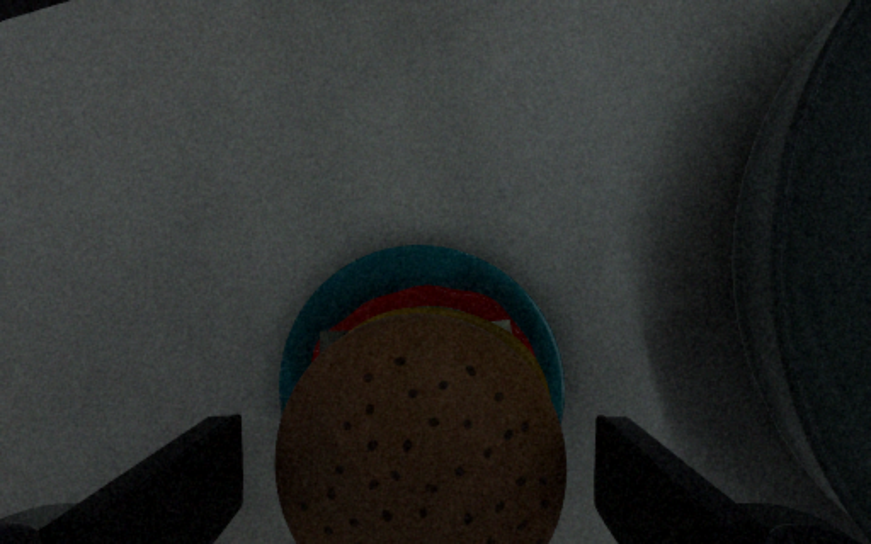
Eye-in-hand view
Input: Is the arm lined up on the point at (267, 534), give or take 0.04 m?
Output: no
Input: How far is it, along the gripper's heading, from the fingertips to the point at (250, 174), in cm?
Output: about 4.5 cm
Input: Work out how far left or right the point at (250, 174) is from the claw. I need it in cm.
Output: 6.5 cm left
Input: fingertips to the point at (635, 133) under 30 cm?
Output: yes
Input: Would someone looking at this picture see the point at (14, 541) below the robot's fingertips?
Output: yes
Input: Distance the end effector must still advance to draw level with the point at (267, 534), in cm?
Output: about 4.4 cm
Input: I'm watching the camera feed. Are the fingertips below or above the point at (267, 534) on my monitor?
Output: above
